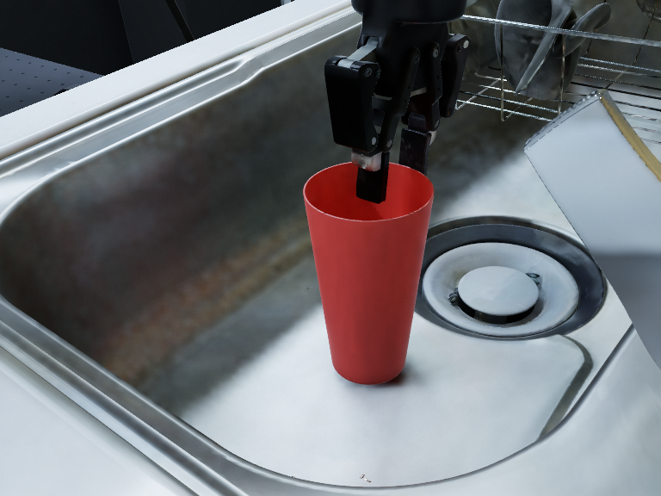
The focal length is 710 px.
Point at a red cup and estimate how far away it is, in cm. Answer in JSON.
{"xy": [379, 251], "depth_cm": 46.2}
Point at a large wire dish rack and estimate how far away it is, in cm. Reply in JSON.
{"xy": [610, 38], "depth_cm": 60.4}
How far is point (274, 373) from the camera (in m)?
0.563
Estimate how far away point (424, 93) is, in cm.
49.4
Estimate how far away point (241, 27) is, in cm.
66.8
